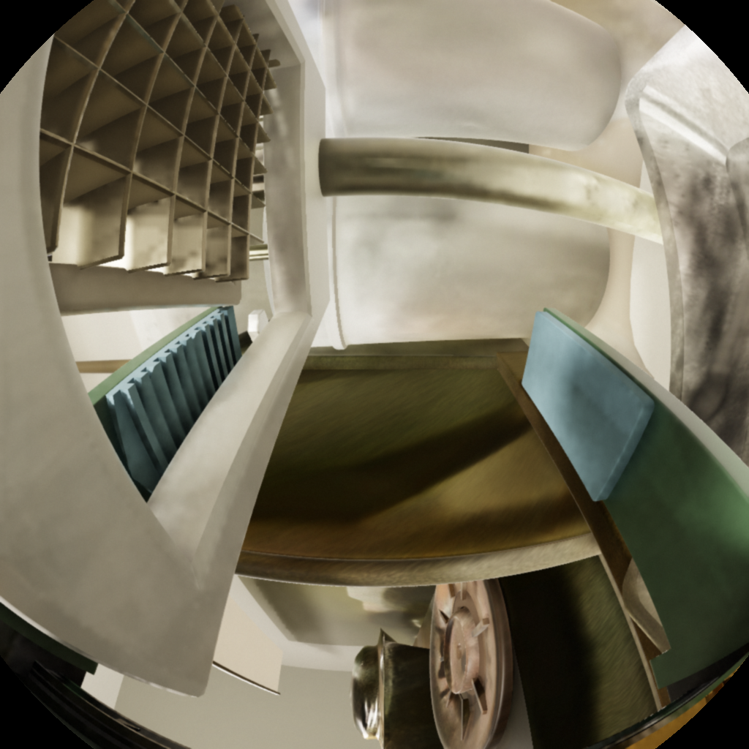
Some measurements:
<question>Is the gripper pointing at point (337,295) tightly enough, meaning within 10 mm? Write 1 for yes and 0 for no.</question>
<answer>0</answer>
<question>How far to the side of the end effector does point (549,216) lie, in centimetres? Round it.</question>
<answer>11 cm right.</answer>
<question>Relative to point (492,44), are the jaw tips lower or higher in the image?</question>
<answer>Lower.</answer>
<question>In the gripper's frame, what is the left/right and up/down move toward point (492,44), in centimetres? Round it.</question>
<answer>6 cm right, 15 cm up.</answer>
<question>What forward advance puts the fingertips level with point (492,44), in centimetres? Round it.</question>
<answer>11 cm.</answer>
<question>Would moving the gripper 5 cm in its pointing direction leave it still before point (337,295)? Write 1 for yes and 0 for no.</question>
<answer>1</answer>
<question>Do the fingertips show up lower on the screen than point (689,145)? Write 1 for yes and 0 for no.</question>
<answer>1.</answer>
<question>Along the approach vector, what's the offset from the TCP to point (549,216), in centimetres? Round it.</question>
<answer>13 cm.</answer>
